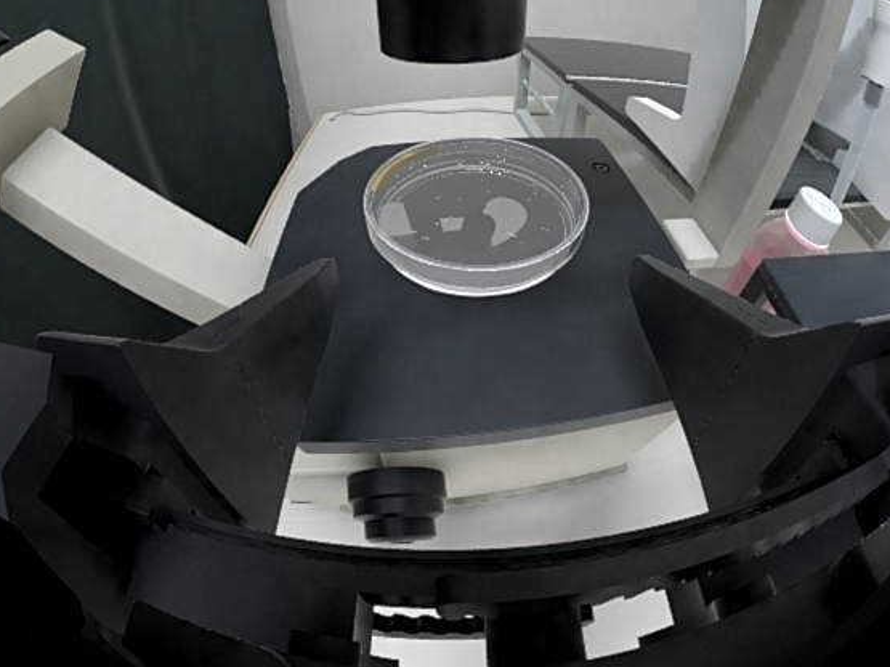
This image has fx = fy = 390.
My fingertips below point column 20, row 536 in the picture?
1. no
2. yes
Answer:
1. no
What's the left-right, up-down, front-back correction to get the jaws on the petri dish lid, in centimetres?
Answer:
1 centimeter to the left, 0 centimeters up and 5 centimeters forward
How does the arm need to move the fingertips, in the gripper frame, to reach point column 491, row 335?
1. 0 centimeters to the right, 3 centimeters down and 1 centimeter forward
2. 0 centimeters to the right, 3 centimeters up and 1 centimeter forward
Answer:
1. 0 centimeters to the right, 3 centimeters down and 1 centimeter forward
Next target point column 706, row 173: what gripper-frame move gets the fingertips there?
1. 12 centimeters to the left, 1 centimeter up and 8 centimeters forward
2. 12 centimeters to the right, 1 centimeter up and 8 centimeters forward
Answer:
2. 12 centimeters to the right, 1 centimeter up and 8 centimeters forward
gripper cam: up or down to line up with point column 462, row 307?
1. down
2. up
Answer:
1. down
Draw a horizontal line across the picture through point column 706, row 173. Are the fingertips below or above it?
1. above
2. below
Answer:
2. below
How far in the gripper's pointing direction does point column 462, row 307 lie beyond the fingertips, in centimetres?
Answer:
2 centimeters
